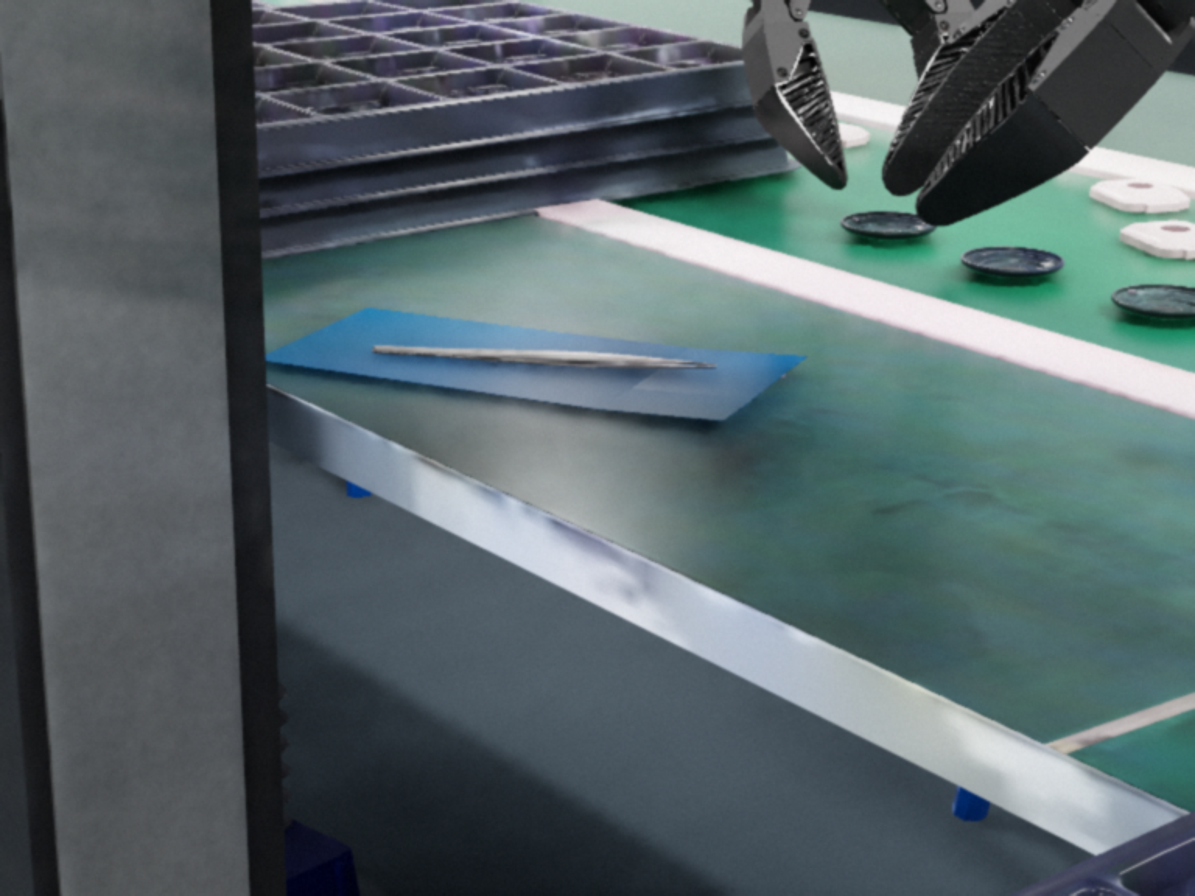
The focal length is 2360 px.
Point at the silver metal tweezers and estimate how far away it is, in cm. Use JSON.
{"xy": [601, 361], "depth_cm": 87.8}
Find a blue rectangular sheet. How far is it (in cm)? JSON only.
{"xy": [746, 369], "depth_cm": 86.9}
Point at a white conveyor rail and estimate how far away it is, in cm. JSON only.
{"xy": [949, 319], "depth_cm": 94.9}
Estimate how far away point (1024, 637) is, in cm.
64.4
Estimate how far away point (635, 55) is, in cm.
123.5
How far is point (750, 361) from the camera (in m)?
0.879
